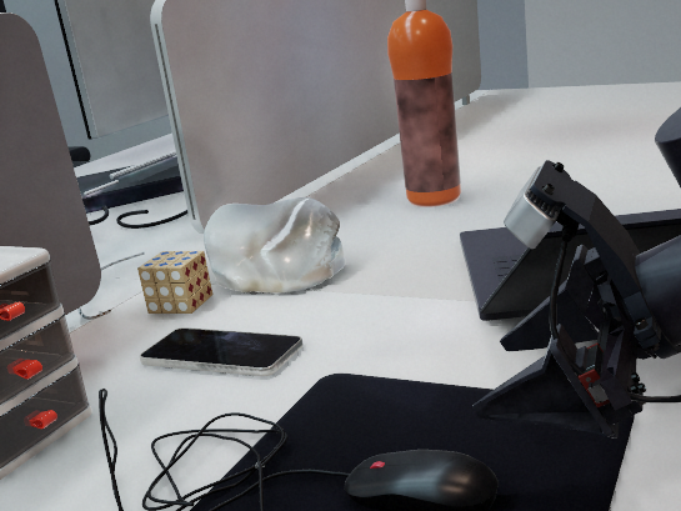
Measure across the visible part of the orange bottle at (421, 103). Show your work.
True span ≈ 8.6 cm
Edges: (396, 105), (454, 101)
Apparent span = sqrt((454 - 396)^2 + (105 - 101)^2) = 58 px
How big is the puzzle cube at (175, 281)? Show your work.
True span ≈ 7.9 cm
Edges: (142, 289), (208, 275)
Apparent span = sqrt((208 - 142)^2 + (289 - 275)^2) = 67 px
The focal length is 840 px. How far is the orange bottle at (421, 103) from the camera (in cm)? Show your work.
Depth = focal length * true span / apparent span = 840 * 8.6 / 58 = 124.6 cm
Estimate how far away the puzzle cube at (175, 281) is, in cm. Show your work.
Depth = focal length * true span / apparent span = 840 * 7.9 / 67 = 99.0 cm
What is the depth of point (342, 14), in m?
1.483
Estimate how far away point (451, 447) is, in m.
0.654
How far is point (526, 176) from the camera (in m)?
1.394
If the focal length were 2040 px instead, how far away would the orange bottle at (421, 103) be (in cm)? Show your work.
Depth = focal length * true span / apparent span = 2040 * 8.6 / 58 = 302.5 cm
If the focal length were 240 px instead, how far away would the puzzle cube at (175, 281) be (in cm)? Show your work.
Depth = focal length * true span / apparent span = 240 * 7.9 / 67 = 28.3 cm
